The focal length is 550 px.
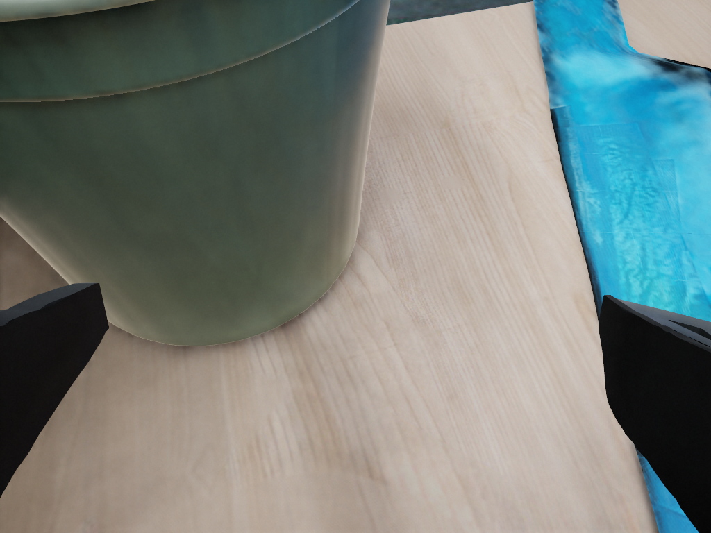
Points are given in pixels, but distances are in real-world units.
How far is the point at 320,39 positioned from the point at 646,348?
4.78 inches

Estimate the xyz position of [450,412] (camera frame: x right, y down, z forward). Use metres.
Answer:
(0.045, 0.069, 0.260)

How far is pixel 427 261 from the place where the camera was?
30.9cm

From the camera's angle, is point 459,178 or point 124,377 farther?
point 459,178

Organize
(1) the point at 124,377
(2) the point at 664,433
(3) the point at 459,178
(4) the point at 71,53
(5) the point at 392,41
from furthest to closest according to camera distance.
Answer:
(5) the point at 392,41 → (3) the point at 459,178 → (1) the point at 124,377 → (4) the point at 71,53 → (2) the point at 664,433

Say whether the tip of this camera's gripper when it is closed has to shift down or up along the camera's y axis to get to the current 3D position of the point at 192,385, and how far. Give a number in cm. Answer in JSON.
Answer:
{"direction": "down", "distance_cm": 4.4}

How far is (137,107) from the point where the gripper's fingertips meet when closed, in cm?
9.3

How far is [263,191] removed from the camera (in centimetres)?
19.1

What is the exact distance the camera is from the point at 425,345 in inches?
11.03

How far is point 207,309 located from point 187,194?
0.081m

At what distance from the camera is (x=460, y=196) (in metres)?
0.337

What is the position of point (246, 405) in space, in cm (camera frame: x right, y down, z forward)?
(-5.2, 6.6, 26.2)

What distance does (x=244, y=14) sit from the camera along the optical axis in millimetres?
130

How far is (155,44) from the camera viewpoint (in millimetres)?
125

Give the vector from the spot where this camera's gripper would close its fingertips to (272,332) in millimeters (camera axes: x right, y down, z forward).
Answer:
(-41, 20, 197)

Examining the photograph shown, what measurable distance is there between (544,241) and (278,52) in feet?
0.717

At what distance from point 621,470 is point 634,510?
1.6cm

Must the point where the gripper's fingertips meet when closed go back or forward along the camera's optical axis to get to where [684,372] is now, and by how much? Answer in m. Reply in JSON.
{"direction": "back", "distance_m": 0.022}

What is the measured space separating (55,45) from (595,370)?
0.850ft

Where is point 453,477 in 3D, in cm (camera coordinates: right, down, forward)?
(4.3, 9.3, 24.4)

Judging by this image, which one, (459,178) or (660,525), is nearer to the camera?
(660,525)

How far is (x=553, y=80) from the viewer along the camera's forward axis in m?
0.396

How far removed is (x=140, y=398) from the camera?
265 millimetres

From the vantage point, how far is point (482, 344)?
28.0cm

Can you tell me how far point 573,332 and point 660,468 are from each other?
0.738 ft

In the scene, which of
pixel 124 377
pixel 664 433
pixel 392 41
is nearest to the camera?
pixel 664 433

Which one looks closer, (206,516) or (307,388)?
(206,516)
